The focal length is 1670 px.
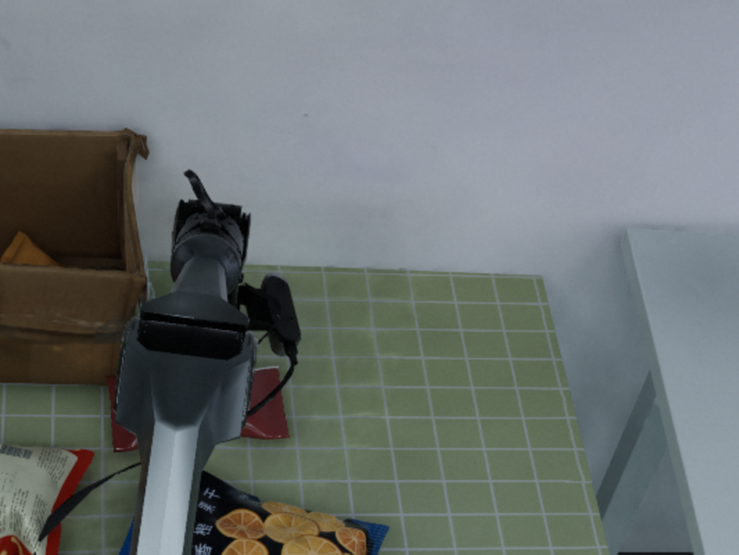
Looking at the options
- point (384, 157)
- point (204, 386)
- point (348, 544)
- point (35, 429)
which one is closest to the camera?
point (204, 386)

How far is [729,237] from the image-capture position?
1.803 metres

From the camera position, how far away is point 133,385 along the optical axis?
3.823ft

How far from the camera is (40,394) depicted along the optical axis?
164.2 cm

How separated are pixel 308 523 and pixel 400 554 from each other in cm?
11.3

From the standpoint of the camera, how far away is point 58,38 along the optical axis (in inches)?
61.46

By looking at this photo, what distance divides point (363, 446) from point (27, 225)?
41.7 cm

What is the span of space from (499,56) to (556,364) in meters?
0.346

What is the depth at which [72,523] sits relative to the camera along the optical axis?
154.6cm

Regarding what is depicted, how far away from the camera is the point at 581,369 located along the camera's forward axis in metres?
2.008

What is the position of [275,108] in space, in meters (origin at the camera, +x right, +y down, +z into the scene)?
(-0.093, -0.167, 1.652)

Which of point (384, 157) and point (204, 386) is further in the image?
point (384, 157)

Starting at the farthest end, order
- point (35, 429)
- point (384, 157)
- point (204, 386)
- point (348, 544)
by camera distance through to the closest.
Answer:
point (384, 157), point (35, 429), point (348, 544), point (204, 386)

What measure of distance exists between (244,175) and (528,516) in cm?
45.0

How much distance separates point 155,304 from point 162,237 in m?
0.554

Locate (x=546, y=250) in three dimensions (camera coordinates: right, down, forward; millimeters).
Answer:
(196, -30, 1845)

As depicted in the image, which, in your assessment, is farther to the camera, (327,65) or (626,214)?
(626,214)

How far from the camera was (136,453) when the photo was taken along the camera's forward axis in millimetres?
1612

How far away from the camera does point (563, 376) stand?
176.1cm

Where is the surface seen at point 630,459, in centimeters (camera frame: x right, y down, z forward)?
(30.2, 21.1, 193.4)

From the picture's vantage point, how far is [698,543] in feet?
5.023

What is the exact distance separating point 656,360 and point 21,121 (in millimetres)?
672

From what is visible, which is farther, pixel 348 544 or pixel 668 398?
pixel 668 398
